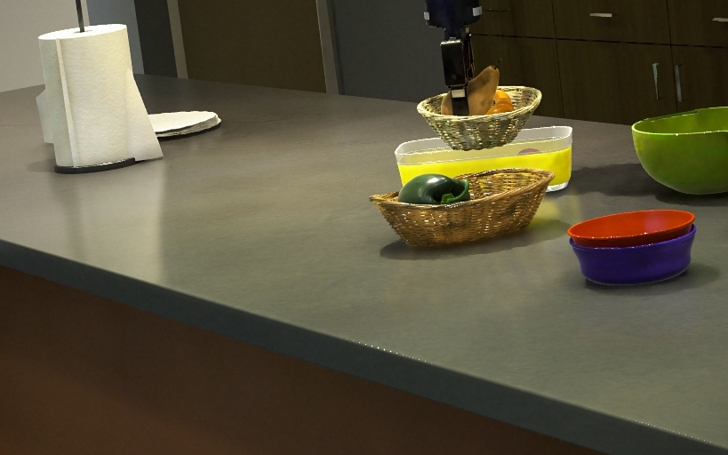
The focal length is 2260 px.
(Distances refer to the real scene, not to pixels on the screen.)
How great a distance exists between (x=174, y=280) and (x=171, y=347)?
0.763 meters

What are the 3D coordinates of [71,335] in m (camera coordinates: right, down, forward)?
(-0.494, 0.183, 3.820)

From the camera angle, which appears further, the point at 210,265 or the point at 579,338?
the point at 210,265

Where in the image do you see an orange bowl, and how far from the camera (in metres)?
[670, 227], 2.495 metres

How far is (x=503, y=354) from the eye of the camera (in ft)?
7.229

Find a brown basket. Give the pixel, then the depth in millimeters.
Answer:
(481, 223), 2713 millimeters

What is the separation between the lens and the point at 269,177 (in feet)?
11.080

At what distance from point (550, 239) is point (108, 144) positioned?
1133mm

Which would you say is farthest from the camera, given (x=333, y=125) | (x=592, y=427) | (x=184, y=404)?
(x=333, y=125)

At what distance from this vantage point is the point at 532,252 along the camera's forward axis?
2.639 m

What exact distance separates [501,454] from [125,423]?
44.19 inches

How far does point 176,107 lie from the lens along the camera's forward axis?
14.005 feet

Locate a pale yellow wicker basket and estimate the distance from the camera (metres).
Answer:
(465, 140), 2.949 metres

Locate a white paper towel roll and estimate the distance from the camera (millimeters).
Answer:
(93, 79), 3603 millimeters

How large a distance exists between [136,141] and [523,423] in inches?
66.24

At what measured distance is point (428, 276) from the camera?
2.582 m

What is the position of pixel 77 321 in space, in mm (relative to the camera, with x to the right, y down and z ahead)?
(-479, 157, 3783)

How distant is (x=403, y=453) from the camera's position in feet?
9.614

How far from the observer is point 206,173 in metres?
3.479

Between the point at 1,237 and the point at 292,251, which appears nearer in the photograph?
the point at 292,251

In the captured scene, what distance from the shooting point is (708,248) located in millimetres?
2549
